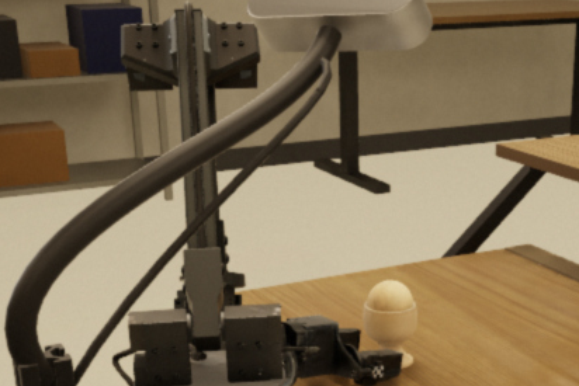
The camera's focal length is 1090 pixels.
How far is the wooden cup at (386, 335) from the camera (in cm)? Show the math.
True span ≈ 4.0 cm
Edges: (368, 335), (412, 335)
Span in the image = 412 - 368 = 44 px
Distance = focal length * true span / span in the image = 1090 * 4.0 / 44 = 99.1 cm
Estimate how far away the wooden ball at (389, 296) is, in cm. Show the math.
True span ≈ 3.9 cm
Edges: (368, 296), (411, 296)
Span in the image = 411 - 368 = 43 px
Distance = focal length * true span / span in the image = 1090 * 3.9 / 43 = 98.9 cm
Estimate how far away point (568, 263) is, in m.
1.305
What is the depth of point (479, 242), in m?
1.345
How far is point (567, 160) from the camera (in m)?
1.216
